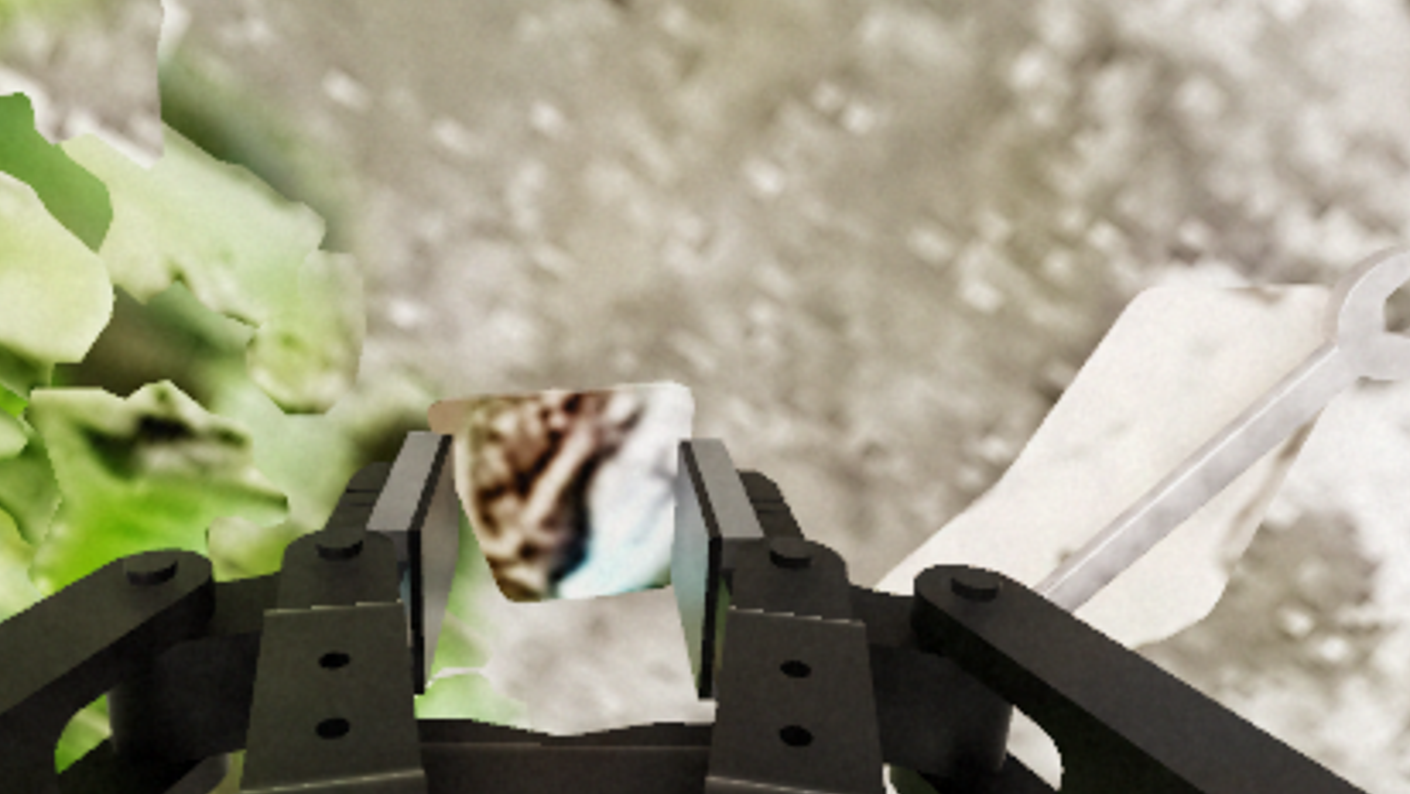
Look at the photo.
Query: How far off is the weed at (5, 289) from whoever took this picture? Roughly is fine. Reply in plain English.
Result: The camera is 15 cm from the weed at (5, 289).
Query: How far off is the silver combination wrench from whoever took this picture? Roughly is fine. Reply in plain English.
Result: The camera is 18 cm from the silver combination wrench.
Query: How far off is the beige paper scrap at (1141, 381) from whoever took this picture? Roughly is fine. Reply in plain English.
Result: The camera is 18 cm from the beige paper scrap at (1141, 381).
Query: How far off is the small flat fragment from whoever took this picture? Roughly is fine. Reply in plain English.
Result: The camera is 15 cm from the small flat fragment.
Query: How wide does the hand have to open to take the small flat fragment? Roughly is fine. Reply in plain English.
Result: 3 cm or so.
